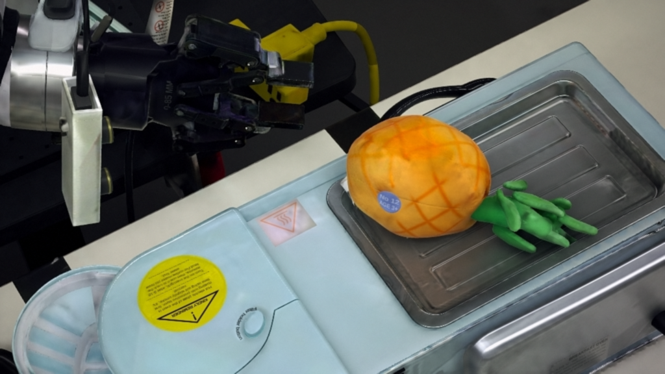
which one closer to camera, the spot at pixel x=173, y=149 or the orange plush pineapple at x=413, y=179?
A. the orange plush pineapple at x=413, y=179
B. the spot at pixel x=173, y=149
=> A. the orange plush pineapple at x=413, y=179
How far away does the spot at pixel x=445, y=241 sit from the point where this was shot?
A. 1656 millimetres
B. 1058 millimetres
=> B. 1058 millimetres
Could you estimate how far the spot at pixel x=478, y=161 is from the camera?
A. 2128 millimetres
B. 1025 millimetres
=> B. 1025 millimetres
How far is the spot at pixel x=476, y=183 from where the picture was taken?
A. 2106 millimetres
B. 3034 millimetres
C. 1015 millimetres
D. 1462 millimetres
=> C. 1015 millimetres
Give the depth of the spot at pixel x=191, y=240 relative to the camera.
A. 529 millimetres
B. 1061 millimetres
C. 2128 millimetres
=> B. 1061 millimetres
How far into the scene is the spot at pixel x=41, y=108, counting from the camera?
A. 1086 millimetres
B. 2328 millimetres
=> A. 1086 millimetres
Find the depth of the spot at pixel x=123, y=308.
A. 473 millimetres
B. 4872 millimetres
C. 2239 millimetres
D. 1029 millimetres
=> D. 1029 millimetres
